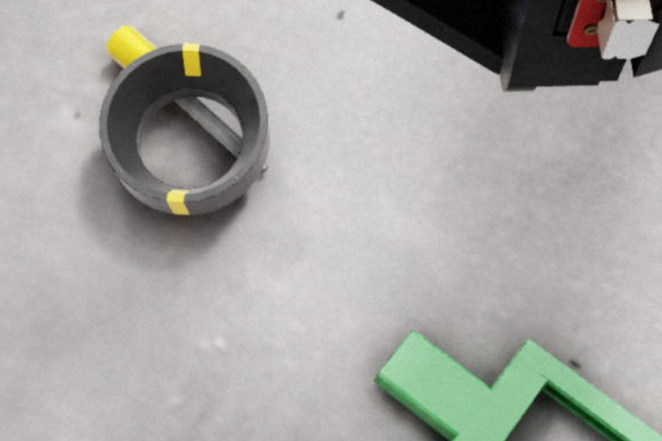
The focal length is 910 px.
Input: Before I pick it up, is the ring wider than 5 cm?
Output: yes
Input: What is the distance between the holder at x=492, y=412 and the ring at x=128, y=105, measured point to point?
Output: about 17 cm
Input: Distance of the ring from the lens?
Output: about 34 cm
